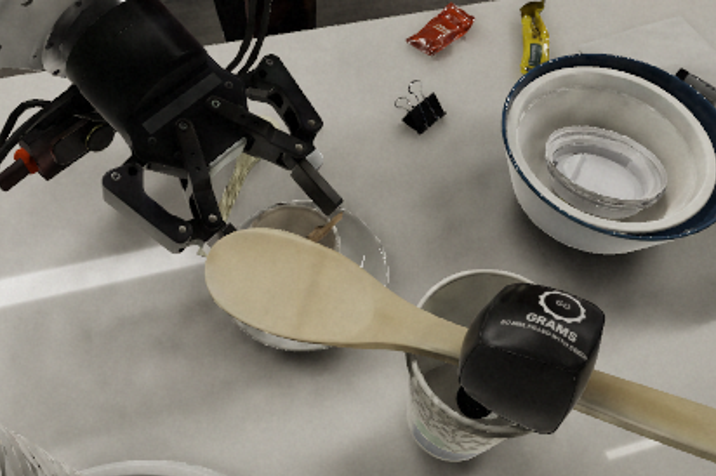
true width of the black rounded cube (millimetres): 54
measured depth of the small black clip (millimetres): 565
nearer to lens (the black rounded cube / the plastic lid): black rounded cube
